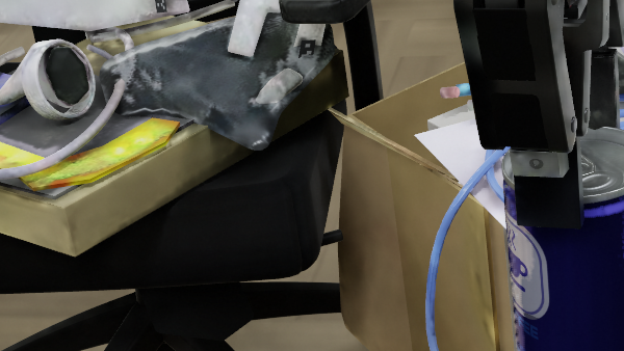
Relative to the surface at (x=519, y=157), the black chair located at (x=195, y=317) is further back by 130 cm.
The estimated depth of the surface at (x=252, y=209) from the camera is 166 cm.
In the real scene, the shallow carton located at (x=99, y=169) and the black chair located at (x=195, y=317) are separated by 26 cm, point to point.
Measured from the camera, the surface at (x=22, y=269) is 173 cm away.
